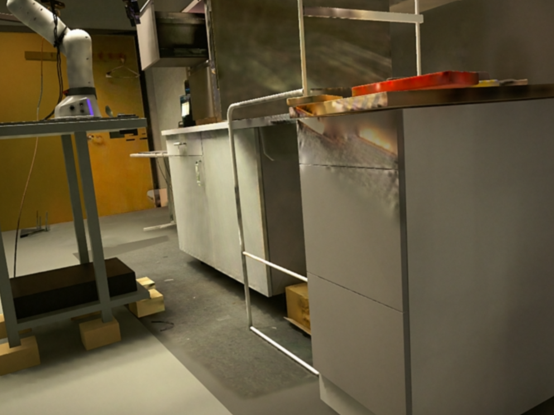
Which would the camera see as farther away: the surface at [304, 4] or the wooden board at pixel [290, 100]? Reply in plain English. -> That would be the surface at [304, 4].
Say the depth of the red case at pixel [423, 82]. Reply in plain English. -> Close to 93 centimeters.
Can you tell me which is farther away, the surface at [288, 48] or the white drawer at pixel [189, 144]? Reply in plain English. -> I'd go with the white drawer at pixel [189, 144].
